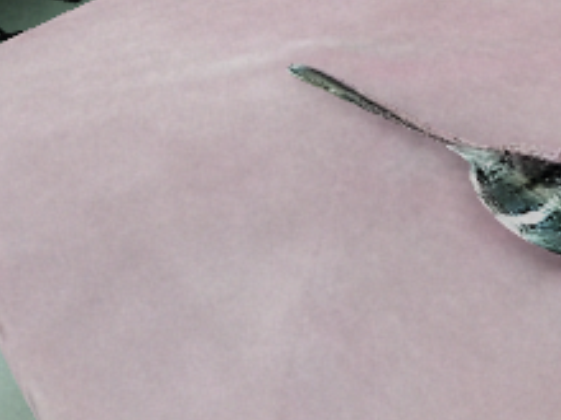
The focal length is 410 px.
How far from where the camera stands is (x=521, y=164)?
0.109 m

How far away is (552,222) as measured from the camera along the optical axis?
0.097 meters

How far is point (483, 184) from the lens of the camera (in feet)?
0.346

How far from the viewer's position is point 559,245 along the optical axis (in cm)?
8.8

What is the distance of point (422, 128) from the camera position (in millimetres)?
130

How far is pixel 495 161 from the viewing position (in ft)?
0.364

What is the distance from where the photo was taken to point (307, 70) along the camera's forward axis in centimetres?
18.7

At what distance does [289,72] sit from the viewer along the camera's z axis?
0.191 m
